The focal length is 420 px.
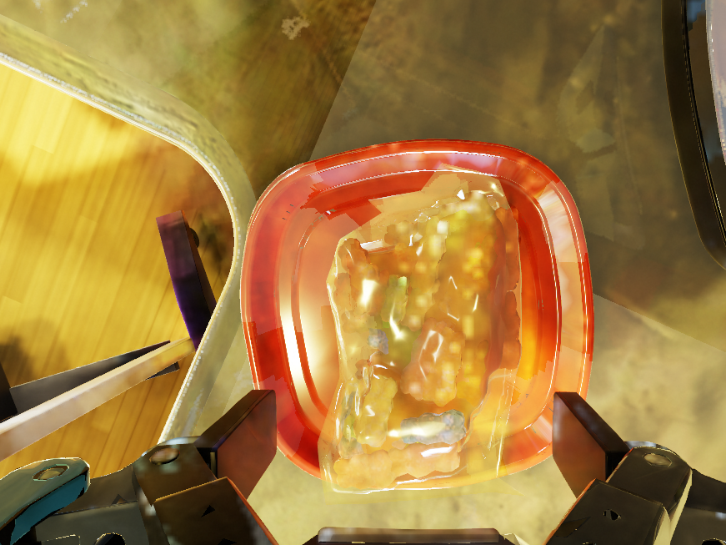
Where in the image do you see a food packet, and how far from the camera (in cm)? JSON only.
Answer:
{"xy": [433, 367], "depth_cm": 16.8}

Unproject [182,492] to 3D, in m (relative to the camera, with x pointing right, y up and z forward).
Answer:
(-0.028, -0.035, 0.073)

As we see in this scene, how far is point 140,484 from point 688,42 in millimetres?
221

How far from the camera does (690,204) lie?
169mm

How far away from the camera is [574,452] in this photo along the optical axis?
10.6cm

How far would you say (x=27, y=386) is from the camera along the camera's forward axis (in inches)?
46.30

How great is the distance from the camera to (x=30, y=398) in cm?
117.9

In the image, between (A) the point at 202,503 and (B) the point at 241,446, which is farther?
(B) the point at 241,446

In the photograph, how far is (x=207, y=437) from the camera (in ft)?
0.342

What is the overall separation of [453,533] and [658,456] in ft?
0.159

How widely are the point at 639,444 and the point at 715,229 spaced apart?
11.9cm

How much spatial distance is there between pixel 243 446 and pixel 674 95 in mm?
207

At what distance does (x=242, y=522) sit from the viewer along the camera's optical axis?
6.4cm

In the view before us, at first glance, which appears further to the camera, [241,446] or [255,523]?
[241,446]

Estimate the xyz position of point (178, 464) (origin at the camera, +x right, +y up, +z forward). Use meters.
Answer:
(-0.035, -0.038, 0.090)

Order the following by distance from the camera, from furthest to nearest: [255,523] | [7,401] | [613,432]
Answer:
[7,401] → [613,432] → [255,523]

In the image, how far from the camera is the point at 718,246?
0.524ft

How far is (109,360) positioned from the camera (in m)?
1.139
